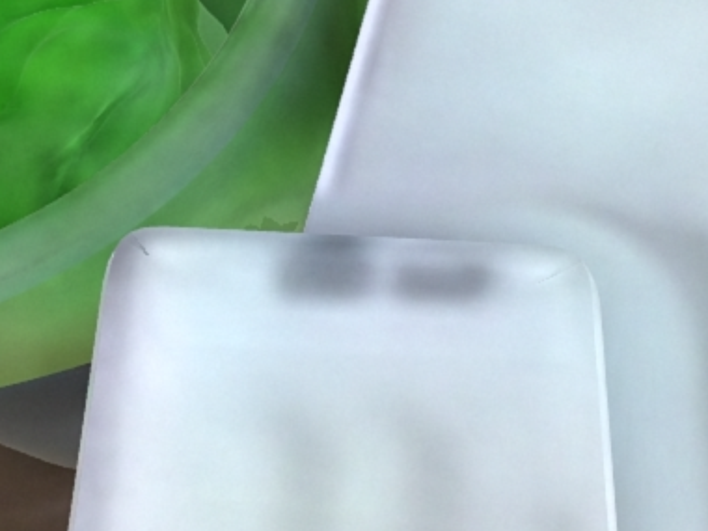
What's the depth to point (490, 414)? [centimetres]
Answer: roughly 11.7 centimetres
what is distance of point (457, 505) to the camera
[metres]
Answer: roughly 0.113 metres
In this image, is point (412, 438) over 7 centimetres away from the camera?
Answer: yes
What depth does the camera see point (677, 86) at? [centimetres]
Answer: roughly 17.0 centimetres
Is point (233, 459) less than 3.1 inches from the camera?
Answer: no
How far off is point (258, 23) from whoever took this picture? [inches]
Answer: roughly 10.2 inches
